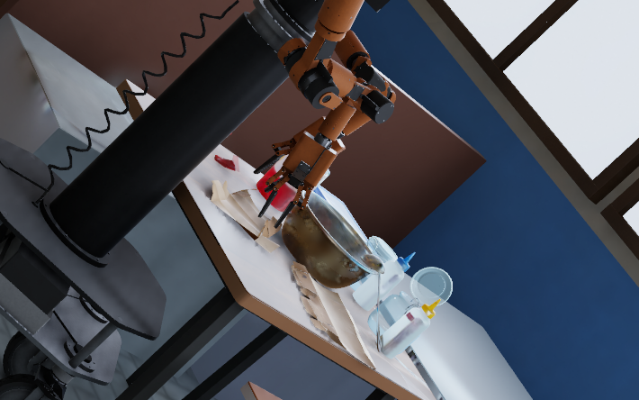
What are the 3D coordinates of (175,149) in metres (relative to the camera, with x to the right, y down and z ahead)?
(-0.289, -0.102, 3.909)

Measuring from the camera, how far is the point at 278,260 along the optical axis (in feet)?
13.658

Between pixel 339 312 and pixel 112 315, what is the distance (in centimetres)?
58.5

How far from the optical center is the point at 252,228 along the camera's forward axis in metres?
4.173

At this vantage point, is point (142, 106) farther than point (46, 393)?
Yes

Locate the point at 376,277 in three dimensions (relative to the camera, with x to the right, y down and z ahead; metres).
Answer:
(0.130, 0.177, 4.419)

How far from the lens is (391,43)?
618.9cm

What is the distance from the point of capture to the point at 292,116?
17.615 ft

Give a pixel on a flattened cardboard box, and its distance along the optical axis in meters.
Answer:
(249, 216), 4.236 meters

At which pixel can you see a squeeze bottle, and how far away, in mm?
(398, 333), 4255 mm

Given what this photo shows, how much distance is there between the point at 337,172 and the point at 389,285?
3.936 feet

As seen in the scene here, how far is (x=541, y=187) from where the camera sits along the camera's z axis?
5671 mm

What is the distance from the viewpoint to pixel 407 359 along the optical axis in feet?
14.452

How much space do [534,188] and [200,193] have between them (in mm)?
1836

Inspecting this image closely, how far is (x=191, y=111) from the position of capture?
388.9 centimetres

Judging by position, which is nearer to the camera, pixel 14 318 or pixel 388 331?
pixel 14 318

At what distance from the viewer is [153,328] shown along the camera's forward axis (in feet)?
13.096

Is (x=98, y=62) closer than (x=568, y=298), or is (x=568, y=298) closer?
(x=98, y=62)

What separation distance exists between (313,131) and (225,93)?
436 mm
